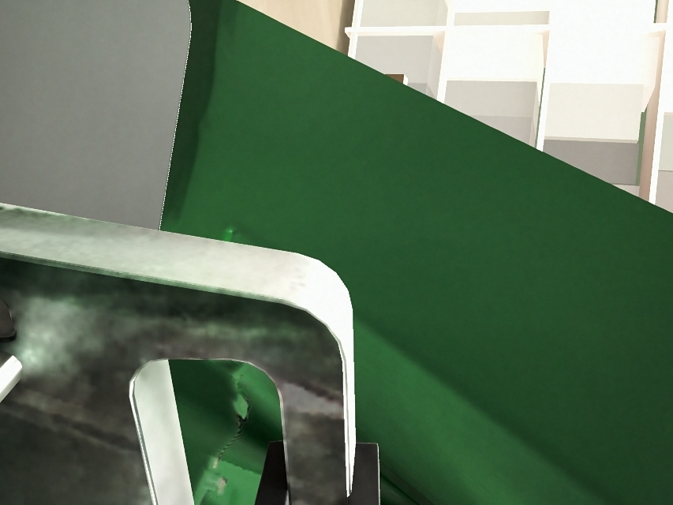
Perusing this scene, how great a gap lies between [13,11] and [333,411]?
1.228 feet

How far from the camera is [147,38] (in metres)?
0.51

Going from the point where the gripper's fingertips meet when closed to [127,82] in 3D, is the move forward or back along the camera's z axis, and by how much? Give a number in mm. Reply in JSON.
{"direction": "forward", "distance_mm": 330}

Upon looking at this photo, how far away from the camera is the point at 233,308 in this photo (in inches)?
4.60

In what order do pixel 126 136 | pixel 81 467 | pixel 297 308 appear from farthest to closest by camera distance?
pixel 126 136
pixel 81 467
pixel 297 308

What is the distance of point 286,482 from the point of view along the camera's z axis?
0.456 feet

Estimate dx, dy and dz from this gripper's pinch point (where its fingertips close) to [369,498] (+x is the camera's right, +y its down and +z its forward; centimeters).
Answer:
(1.0, -0.4, -2.4)

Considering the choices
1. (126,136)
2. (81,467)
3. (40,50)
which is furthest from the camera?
(126,136)

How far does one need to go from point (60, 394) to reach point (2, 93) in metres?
0.32

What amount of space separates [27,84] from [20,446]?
331 millimetres

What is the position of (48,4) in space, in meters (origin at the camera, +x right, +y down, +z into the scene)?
(-0.188, -0.162, 0.411)

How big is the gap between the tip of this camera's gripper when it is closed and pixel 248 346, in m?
0.06

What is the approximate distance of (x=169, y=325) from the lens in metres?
0.12

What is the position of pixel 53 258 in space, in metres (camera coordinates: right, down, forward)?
(-0.053, 0.001, 0.117)

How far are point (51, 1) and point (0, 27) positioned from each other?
0.05m

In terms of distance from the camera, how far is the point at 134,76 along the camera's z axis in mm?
495

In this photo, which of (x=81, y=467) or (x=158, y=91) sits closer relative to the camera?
(x=81, y=467)

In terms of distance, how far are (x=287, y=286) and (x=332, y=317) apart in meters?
0.01

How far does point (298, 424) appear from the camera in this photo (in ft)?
0.42

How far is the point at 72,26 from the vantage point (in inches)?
17.00

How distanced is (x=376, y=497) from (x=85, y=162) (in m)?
0.39

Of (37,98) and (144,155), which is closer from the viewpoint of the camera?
(37,98)

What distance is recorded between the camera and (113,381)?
0.415 ft

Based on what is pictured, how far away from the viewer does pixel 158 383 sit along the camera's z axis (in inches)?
5.58

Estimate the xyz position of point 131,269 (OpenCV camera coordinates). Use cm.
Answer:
(-3.8, 0.3, 11.7)

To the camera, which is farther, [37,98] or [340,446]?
[37,98]
